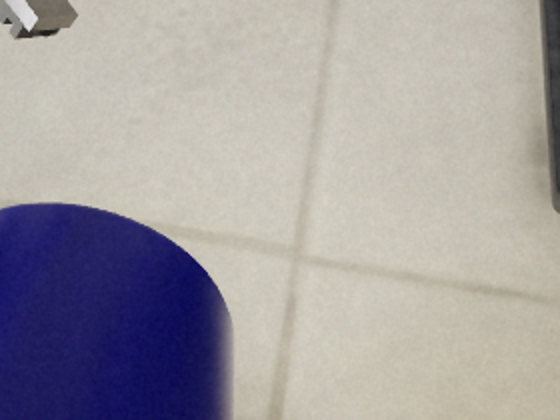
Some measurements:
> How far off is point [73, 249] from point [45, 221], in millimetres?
~10 mm
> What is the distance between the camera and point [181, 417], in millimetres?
~131 mm
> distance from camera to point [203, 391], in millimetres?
~141 mm
